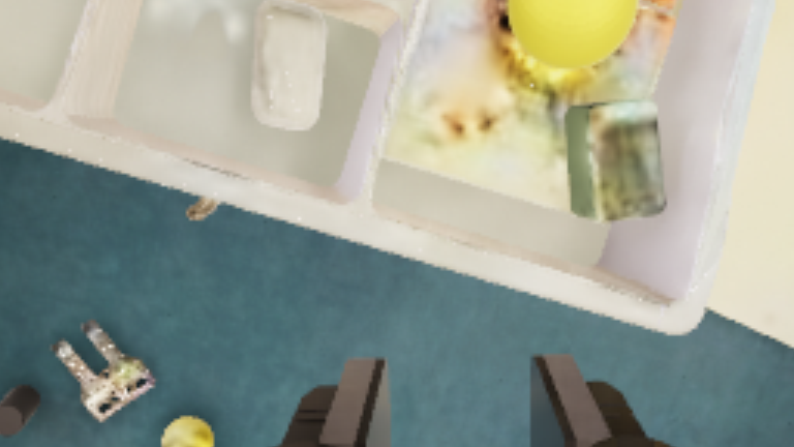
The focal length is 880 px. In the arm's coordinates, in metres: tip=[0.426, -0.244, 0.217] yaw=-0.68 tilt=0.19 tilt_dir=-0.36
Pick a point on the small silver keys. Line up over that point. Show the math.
Small silver keys: at (119, 364)
Spot straight below the gripper: (342, 213)
Gap right in the image ≈ -0.110 m
Gap up in the image ≈ -0.068 m
Image right, in the arm's axes = (cos(yaw), sin(yaw)) = (cos(-0.68), sin(-0.68)) = (0.778, -0.629)
Image up, in the arm's axes = (-sin(yaw), cos(yaw)) = (0.629, 0.778)
Move = gap right * image right + gap up * image up = -0.110 * (0.778, -0.629) + (-0.068) * (0.629, 0.778) = (-0.128, 0.016) m
Target = tip + move = (0.426, -0.244) + (-0.128, 0.016) = (0.298, -0.228) m
Distance to move = sqrt((-0.128)^2 + 0.016^2) = 0.129 m
Lined up to begin with (within 0.02 m)? 0.129 >= 0.02, so no
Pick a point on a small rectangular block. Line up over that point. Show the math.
Small rectangular block: at (597, 135)
Spot straight below the gripper: (342, 213)
Gap right in the image ≈ 0.048 m
Gap up in the image ≈ 0.045 m
Image right, in the arm's axes = (cos(yaw), sin(yaw)) = (cos(-0.68), sin(-0.68)) = (0.778, -0.629)
Image up, in the arm's axes = (-sin(yaw), cos(yaw)) = (0.629, 0.778)
Move = gap right * image right + gap up * image up = 0.048 * (0.778, -0.629) + 0.045 * (0.629, 0.778) = (0.066, 0.005) m
Target = tip + move = (0.426, -0.244) + (0.066, 0.005) = (0.492, -0.239) m
Distance to move = sqrt(0.066^2 + 0.005^2) = 0.066 m
Lined up to begin with (within 0.02 m)? 0.066 >= 0.02, so no
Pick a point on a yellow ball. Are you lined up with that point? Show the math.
Yellow ball: at (600, 1)
Spot straight below the gripper: (342, 213)
Gap right in the image ≈ 0.046 m
Gap up in the image ≈ 0.076 m
Image right, in the arm's axes = (cos(yaw), sin(yaw)) = (cos(-0.68), sin(-0.68)) = (0.778, -0.629)
Image up, in the arm's axes = (-sin(yaw), cos(yaw)) = (0.629, 0.778)
Move = gap right * image right + gap up * image up = 0.046 * (0.778, -0.629) + 0.076 * (0.629, 0.778) = (0.084, 0.030) m
Target = tip + move = (0.426, -0.244) + (0.084, 0.030) = (0.510, -0.214) m
Distance to move = sqrt(0.084^2 + 0.030^2) = 0.089 m
Lined up (within 0.02 m)? 0.089 >= 0.02, so no
